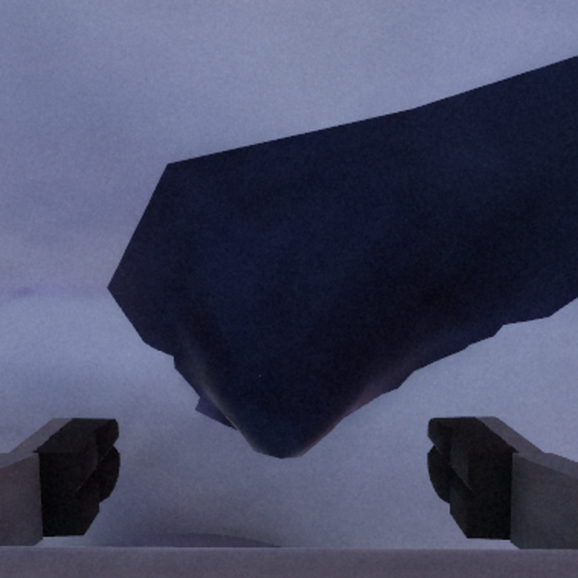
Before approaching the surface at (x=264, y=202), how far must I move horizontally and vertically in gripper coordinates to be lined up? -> Left 2 mm, up 65 mm
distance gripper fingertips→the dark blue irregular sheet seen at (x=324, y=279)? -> 53 mm
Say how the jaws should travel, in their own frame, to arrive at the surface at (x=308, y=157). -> Right 12 mm, up 79 mm, forward 34 mm
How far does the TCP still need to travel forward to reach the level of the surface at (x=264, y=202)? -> 37 mm
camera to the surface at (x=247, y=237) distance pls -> 121 mm
